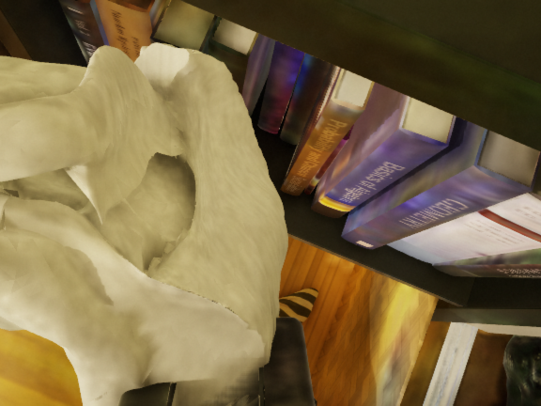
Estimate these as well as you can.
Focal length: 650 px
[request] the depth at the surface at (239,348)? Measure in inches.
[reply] 3.3 in
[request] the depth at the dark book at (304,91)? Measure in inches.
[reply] 16.5 in
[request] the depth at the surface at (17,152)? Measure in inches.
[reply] 2.8 in
